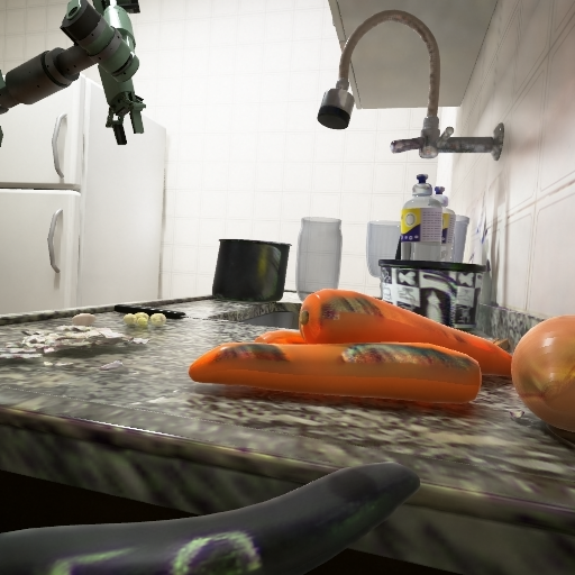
Tell me if the clear glass container at [309, 275] is farther away than the orange carrot at [423, 363].
[A] Yes
[B] No
A
Distance of the clear detergent bottle at [421, 225] from the lens?
[A] 64.6cm
[B] 29.1cm
[C] 96.3cm
[D] 43.4cm
A
How far is the knife at [171, 313] from me, looking through this camera?
[A] 55.1cm
[B] 165.5cm
[C] 95.5cm
A
The spot at [289, 513] — depth?
[A] 15.7cm
[B] 9.7cm
B
Give me the depth of the large black pot at [242, 262].
[A] 86.1cm
[B] 46.8cm
A
